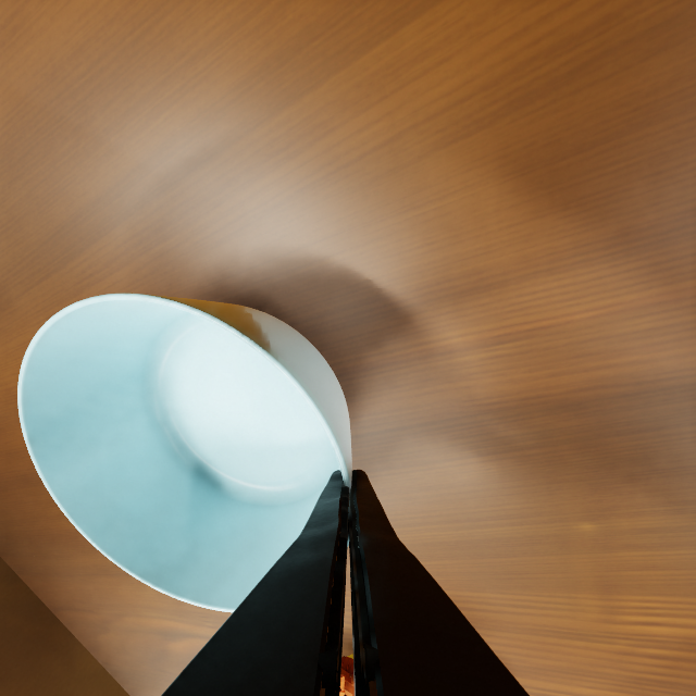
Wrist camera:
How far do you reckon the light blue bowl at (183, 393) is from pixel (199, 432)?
The light blue bowl at (183, 393) and pixel (199, 432) are 2.2 cm apart.
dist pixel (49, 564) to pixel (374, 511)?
Measured point to point, pixel (49, 564) and pixel (374, 511) are 40.5 cm apart.
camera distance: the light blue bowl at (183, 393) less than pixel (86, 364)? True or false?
False.
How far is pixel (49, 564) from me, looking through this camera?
Relative to the camera, pixel (49, 564) sits at a depth of 28.8 cm.
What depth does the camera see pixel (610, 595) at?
The image puts pixel (610, 595) at a depth of 15.0 cm.
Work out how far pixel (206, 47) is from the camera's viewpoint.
The distance between the lens and pixel (206, 47) is 10.2 cm.
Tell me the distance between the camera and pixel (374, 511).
The camera's distance to pixel (374, 511) comes out to 6.8 cm.
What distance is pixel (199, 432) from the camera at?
The distance between the lens and pixel (199, 432) is 14.9 cm.
